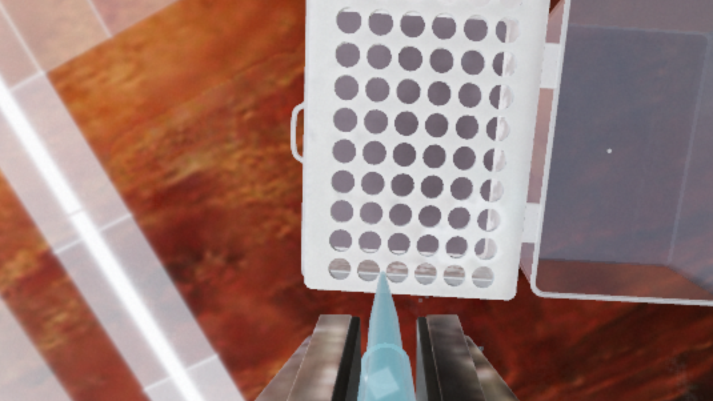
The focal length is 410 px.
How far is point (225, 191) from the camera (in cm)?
20.3
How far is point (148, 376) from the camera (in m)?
0.221
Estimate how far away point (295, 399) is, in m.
0.045
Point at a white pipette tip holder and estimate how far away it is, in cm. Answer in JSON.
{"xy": [556, 164], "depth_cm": 19.6}
